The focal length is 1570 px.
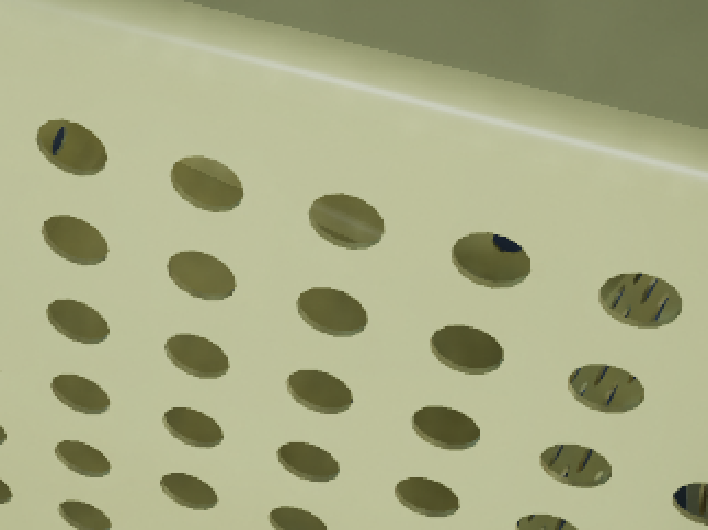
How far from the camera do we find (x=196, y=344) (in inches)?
15.89

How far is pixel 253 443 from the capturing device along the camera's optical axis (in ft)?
0.649

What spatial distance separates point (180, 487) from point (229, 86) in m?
0.242

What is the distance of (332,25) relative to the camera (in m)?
0.151

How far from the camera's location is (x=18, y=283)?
186 mm

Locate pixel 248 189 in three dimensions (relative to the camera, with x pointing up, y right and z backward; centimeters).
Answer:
(0.8, -1.1, -16.3)

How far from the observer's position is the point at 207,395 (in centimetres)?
19.3

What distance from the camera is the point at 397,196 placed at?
15.8 centimetres

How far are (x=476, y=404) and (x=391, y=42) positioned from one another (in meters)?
0.048

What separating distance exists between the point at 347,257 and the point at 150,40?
3.3 centimetres

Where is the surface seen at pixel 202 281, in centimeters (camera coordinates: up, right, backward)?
(-0.4, -4.0, -41.4)

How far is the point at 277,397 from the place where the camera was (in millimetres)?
189

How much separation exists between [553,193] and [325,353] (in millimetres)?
40

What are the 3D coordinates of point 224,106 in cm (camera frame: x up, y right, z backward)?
(1.6, -1.3, -15.5)

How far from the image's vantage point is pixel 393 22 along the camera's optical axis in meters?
0.152

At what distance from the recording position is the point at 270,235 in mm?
168
